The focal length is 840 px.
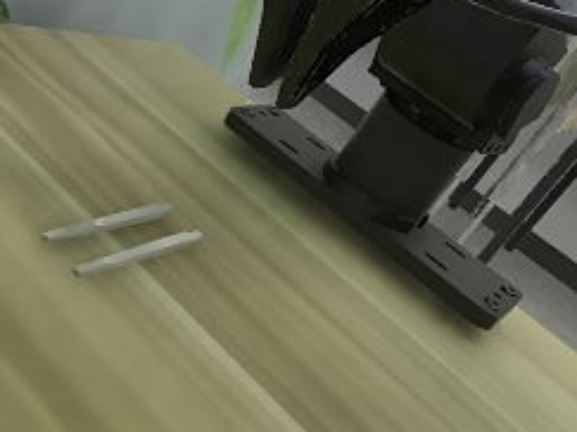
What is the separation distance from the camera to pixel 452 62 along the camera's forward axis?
1.502 feet

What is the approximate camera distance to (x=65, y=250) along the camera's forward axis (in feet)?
1.103

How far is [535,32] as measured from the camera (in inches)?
17.49

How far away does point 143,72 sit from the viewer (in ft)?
1.860

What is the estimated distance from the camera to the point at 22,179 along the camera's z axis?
1.188 ft

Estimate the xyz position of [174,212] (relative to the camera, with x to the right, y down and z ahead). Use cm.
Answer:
(-5.7, -0.2, 42.0)

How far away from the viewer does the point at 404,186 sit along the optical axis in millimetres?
503

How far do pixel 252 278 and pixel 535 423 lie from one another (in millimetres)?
159

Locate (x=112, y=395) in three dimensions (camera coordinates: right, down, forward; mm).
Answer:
(-59, 61, 283)

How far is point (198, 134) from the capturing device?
527 millimetres

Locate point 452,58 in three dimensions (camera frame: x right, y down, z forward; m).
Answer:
(0.081, -0.081, 0.457)

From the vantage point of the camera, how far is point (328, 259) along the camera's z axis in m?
0.479

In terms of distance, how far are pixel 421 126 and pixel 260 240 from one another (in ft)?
0.385

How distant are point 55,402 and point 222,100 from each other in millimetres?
374

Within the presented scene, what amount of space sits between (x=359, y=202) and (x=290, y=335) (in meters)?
0.141

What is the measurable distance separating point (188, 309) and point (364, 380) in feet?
0.291

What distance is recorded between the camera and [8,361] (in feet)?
0.868
